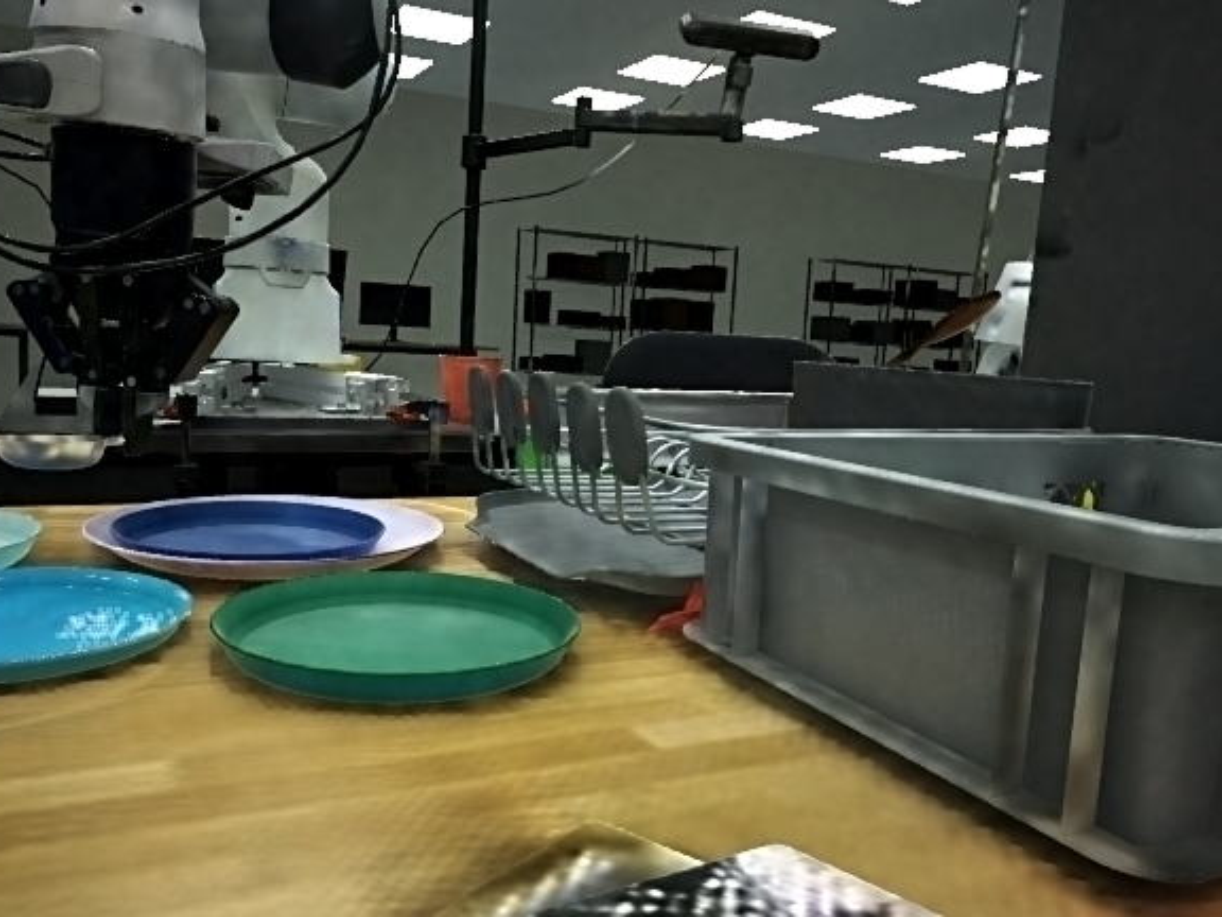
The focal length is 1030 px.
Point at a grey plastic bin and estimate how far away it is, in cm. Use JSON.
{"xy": [1191, 754], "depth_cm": 33.8}
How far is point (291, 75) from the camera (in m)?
0.643
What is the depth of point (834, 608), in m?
0.469
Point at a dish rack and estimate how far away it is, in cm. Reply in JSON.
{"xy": [618, 548], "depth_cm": 70.9}
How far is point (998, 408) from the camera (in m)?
0.757
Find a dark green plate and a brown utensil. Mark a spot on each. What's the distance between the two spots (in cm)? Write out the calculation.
Dark green plate: pixel (414, 614), depth ≈ 58.8 cm
Brown utensil: pixel (955, 323), depth ≈ 85.1 cm
Offset across the image ≈ 45.1 cm
Depth offset = 85.1 - 58.8 = 26.3 cm
Distance = sqrt(offset across the image^2 + depth offset^2) = sqrt(45.1^2 + 26.3^2) = 52.2 cm
